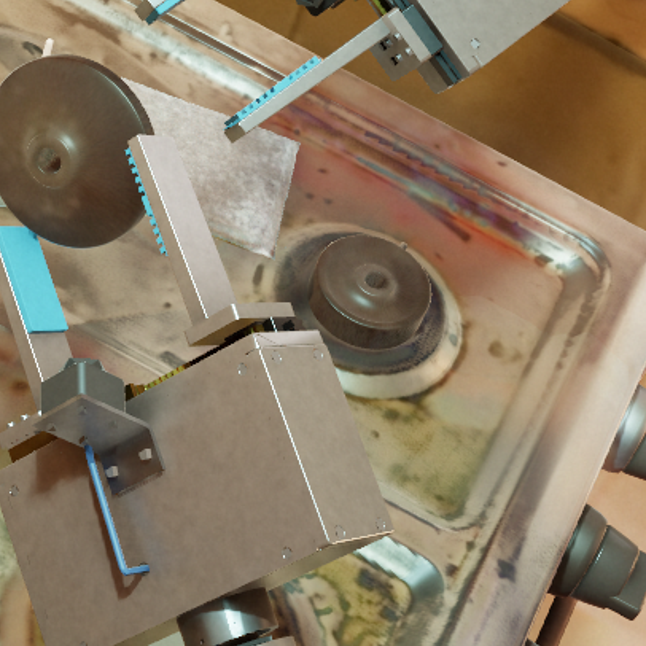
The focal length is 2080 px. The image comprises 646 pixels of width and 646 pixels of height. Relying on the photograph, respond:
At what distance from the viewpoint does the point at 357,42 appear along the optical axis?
0.884m

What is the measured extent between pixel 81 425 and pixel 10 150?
13.0 centimetres

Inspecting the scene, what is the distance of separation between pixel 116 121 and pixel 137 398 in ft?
0.368

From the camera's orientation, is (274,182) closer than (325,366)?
No

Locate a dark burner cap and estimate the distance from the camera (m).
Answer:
[70, 191], 0.834 m

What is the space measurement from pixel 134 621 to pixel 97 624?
0.018 m

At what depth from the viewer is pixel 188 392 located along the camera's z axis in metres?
0.778

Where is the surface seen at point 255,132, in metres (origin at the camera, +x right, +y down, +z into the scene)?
(-0.038, -0.105, 1.152)

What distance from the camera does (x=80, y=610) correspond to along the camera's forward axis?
81.0 centimetres

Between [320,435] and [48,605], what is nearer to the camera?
[320,435]

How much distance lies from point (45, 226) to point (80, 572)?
143 mm

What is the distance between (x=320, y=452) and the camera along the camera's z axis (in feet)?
2.500

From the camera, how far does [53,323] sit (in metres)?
0.848

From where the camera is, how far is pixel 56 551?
817mm

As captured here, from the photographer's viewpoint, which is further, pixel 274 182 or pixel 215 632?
pixel 274 182

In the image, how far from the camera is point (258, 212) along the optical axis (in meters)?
1.117

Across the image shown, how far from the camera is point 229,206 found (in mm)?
1112

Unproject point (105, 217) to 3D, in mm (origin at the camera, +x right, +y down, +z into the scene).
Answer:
(-87, -42, 836)
